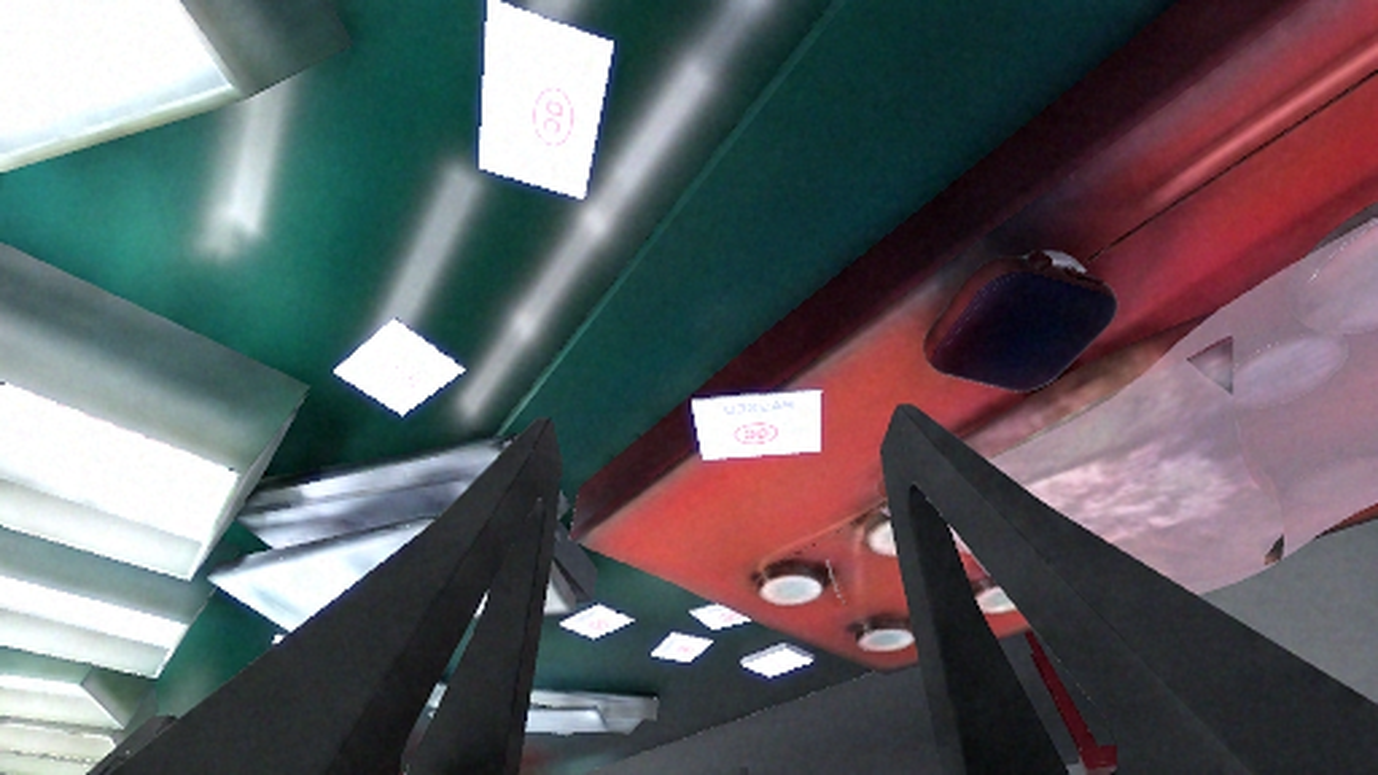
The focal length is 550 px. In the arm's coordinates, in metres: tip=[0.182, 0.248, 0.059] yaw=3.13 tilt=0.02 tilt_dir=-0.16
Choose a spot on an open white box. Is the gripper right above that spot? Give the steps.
Open white box: pixel (165, 396)
Spot straight below the gripper: (714, 203)
Gap right in the picture: about -0.201 m
Gap up in the picture: about -0.061 m
Picture right, in the arm's axes = (cos(yaw), sin(yaw)) = (cos(3.13), sin(3.13)) = (-1.000, 0.012)
Picture up, in the arm's axes = (-sin(yaw), cos(yaw)) = (-0.012, -1.000)
Move = gap right * picture right + gap up * picture up = -0.201 * (-1.000, 0.012) + (-0.061) * (-0.012, -1.000) = (0.202, 0.059) m
New position = tip + move = (0.182, 0.248) + (0.202, 0.059) = (0.384, 0.307) m
Distance to move = sqrt(0.202^2 + 0.059^2) = 0.210 m
Lined up (within 0.02 m)? 0.210 >= 0.02, so no
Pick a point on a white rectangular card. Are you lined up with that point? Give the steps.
White rectangular card: pixel (558, 122)
Spot straight below the gripper: (714, 203)
Gap right in the picture: about -0.047 m
Gap up in the picture: about 0.025 m
Picture right, in the arm's axes = (cos(yaw), sin(yaw)) = (cos(3.13), sin(3.13)) = (-1.000, 0.012)
Picture up, in the arm's axes = (-sin(yaw), cos(yaw)) = (-0.012, -1.000)
Move = gap right * picture right + gap up * picture up = -0.047 * (-1.000, 0.012) + 0.025 * (-0.012, -1.000) = (0.047, -0.026) m
New position = tip + move = (0.182, 0.248) + (0.047, -0.026) = (0.229, 0.222) m
Distance to move = sqrt(0.047^2 + (-0.026)^2) = 0.054 m
Lined up (within 0.02 m)? 0.054 >= 0.02, so no
